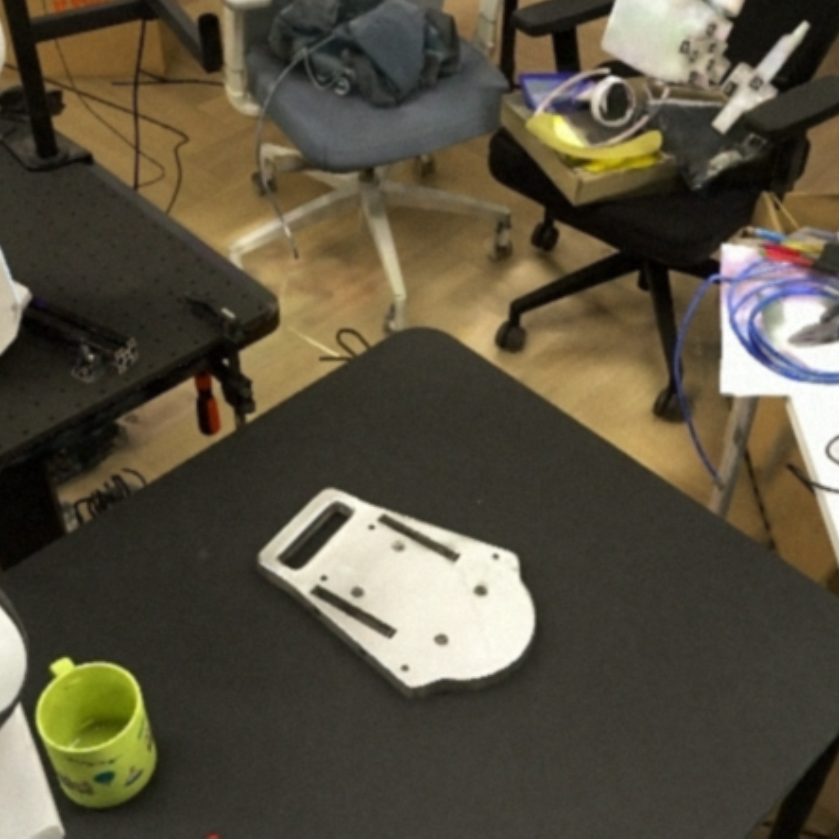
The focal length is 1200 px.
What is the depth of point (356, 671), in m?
1.145
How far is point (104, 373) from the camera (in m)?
1.294
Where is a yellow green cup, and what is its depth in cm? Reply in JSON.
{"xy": [102, 728], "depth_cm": 108.4}
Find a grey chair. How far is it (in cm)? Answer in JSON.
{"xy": [422, 123], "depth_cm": 239.1}
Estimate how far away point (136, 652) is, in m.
1.152
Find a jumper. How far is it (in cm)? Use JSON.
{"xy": [359, 55], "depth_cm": 238.2}
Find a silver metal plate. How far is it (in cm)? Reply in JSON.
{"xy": [426, 616], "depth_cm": 116.9}
